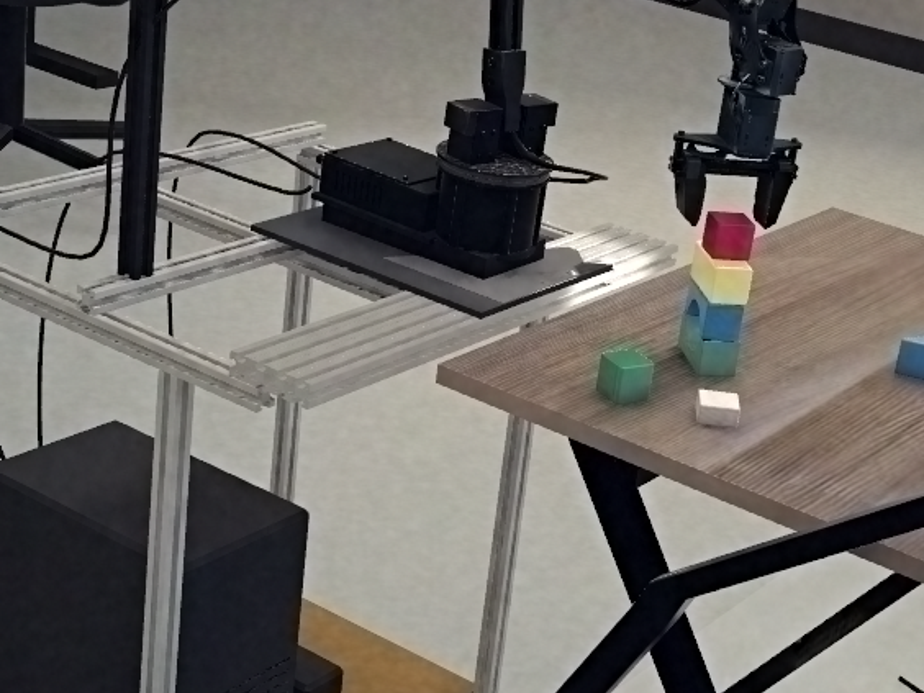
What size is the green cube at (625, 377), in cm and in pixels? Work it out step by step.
Real span ≈ 4.2 cm
Edges: (625, 348), (625, 403)
Span in pixels = 403 - 348 = 55 px
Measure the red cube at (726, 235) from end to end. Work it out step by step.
Real span ≈ 4.0 cm
Edges: (702, 233), (753, 239)
Span in pixels = √((753 - 702)² + (239 - 233)²) = 51 px
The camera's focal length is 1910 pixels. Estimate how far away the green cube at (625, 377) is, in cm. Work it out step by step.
Depth = focal length · real span / span in pixels = 1910 · 4.2 / 55 = 145.9 cm
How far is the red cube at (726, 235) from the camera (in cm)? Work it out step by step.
Depth = focal length · real span / span in pixels = 1910 · 4.0 / 51 = 149.8 cm
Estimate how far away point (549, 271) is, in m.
1.62
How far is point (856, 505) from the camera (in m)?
1.28
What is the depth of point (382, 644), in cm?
207.1
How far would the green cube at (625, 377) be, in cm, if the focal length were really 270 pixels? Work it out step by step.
Depth = focal length · real span / span in pixels = 270 · 4.2 / 55 = 20.6 cm
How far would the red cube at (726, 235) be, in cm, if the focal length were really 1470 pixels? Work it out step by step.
Depth = focal length · real span / span in pixels = 1470 · 4.0 / 51 = 115.3 cm
